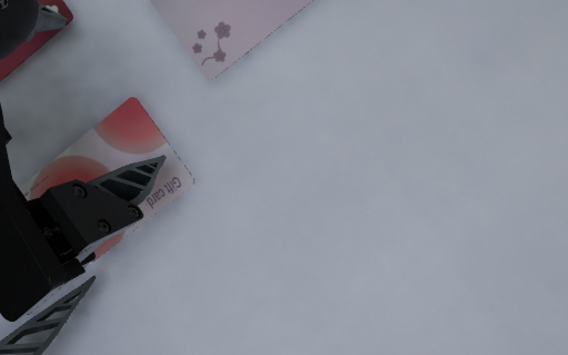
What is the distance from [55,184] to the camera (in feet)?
1.12

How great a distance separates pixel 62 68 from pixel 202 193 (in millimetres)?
97

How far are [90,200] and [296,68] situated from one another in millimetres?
131

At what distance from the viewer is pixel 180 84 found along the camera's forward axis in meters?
0.33

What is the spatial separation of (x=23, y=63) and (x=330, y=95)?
16.0 centimetres

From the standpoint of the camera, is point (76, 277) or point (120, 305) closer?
point (76, 277)

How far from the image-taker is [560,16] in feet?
0.97

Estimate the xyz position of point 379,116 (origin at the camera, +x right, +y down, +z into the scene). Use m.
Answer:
(0.045, -0.029, 0.311)

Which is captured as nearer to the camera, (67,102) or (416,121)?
(416,121)

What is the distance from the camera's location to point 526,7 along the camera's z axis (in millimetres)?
297

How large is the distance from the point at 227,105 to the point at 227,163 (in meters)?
0.03

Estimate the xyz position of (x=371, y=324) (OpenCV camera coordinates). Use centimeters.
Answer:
(4.2, 7.0, 31.7)

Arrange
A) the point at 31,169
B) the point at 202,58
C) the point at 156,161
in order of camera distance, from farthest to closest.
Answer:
the point at 31,169
the point at 202,58
the point at 156,161

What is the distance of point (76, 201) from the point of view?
8.66 inches

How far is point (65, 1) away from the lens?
13.29 inches

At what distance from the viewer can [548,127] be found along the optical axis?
298 mm

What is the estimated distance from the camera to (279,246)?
323mm

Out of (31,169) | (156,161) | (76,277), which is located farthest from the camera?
(31,169)

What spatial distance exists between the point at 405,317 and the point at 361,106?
0.10 m

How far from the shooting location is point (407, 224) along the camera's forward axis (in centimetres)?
31.1

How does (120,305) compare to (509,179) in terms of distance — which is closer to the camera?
(509,179)

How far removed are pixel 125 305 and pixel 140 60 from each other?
0.407 ft

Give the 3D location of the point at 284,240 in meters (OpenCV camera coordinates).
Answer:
(0.000, 0.031, 0.323)
